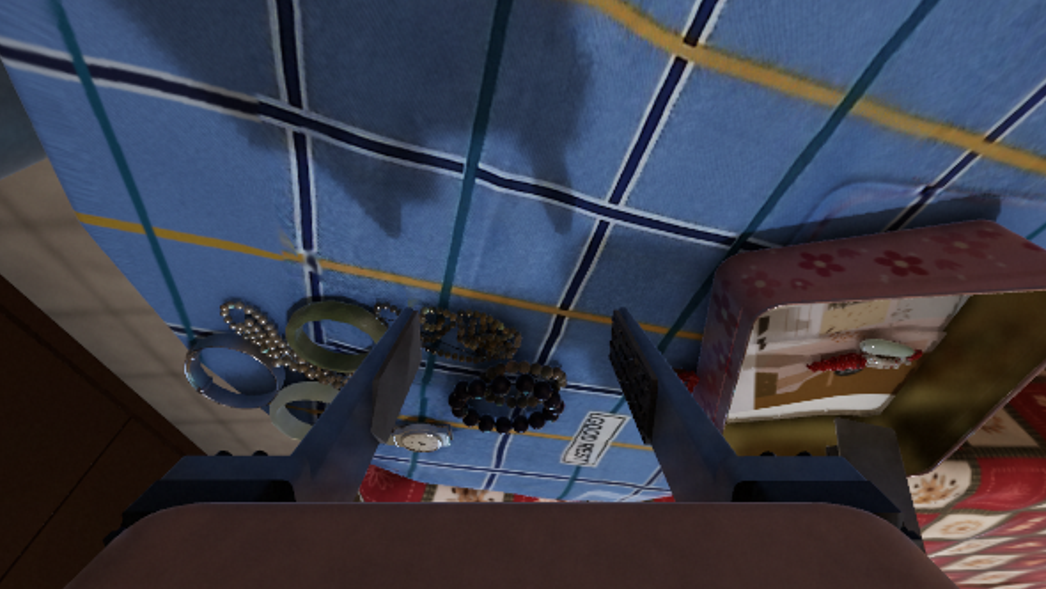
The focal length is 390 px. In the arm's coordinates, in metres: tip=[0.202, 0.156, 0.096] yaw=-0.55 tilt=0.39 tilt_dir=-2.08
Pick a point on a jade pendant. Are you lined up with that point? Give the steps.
Jade pendant: pixel (851, 362)
Going straight down, the gripper lands at: (514, 245)
Gap right in the picture ≈ 0.232 m
Gap up in the picture ≈ -0.093 m
Picture right, in the arm's axes = (cos(yaw), sin(yaw)) = (cos(-0.55), sin(-0.55)) = (0.853, -0.523)
Picture up, in the arm's axes = (-sin(yaw), cos(yaw)) = (0.523, 0.853)
Move = gap right × picture right + gap up × picture up = 0.232 × (0.853, -0.523) + (-0.093) × (0.523, 0.853) = (0.149, -0.201) m
New position = tip + move = (0.202, 0.156) + (0.149, -0.201) = (0.351, -0.045) m
Distance to move = √(0.149² + (-0.201)²) = 0.250 m
Lined up (within 0.02 m)? 0.250 ≥ 0.02, so no
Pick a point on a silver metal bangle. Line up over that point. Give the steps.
Silver metal bangle: pixel (234, 401)
Going straight down, the gripper lands at: (514, 245)
Gap right in the picture ≈ -0.218 m
Gap up in the picture ≈ -0.145 m
Picture right, in the arm's axes = (cos(yaw), sin(yaw)) = (cos(-0.55), sin(-0.55)) = (0.853, -0.523)
Picture up, in the arm's axes = (-sin(yaw), cos(yaw)) = (0.523, 0.853)
Move = gap right × picture right + gap up × picture up = -0.218 × (0.853, -0.523) + (-0.145) × (0.523, 0.853) = (-0.262, -0.010) m
New position = tip + move = (0.202, 0.156) + (-0.262, -0.010) = (-0.060, 0.146) m
Distance to move = √((-0.262)² + (-0.010)²) = 0.262 m
Lined up already (within 0.02 m)? 0.262 ≥ 0.02, so no
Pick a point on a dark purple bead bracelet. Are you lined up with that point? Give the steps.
Dark purple bead bracelet: pixel (502, 423)
Going straight down, the gripper lands at: (514, 245)
Gap right in the picture ≈ -0.011 m
Gap up in the picture ≈ -0.178 m
Picture right, in the arm's axes = (cos(yaw), sin(yaw)) = (cos(-0.55), sin(-0.55)) = (0.853, -0.523)
Picture up, in the arm's axes = (-sin(yaw), cos(yaw)) = (0.523, 0.853)
Move = gap right × picture right + gap up × picture up = -0.011 × (0.853, -0.523) + (-0.178) × (0.523, 0.853) = (-0.102, -0.146) m
New position = tip + move = (0.202, 0.156) + (-0.102, -0.146) = (0.100, 0.010) m
Distance to move = √((-0.102)² + (-0.146)²) = 0.178 m
Lined up (within 0.02 m)? 0.178 ≥ 0.02, so no
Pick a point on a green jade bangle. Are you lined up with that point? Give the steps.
Green jade bangle: pixel (295, 323)
Going straight down, the gripper lands at: (514, 245)
Gap right in the picture ≈ -0.135 m
Gap up in the picture ≈ -0.049 m
Picture right, in the arm's axes = (cos(yaw), sin(yaw)) = (cos(-0.55), sin(-0.55)) = (0.853, -0.523)
Picture up, in the arm's axes = (-sin(yaw), cos(yaw)) = (0.523, 0.853)
Move = gap right × picture right + gap up × picture up = -0.135 × (0.853, -0.523) + (-0.049) × (0.523, 0.853) = (-0.141, 0.029) m
New position = tip + move = (0.202, 0.156) + (-0.141, 0.029) = (0.061, 0.185) m
Distance to move = √((-0.141)² + 0.029²) = 0.144 m
Lined up (within 0.02 m)? 0.144 ≥ 0.02, so no
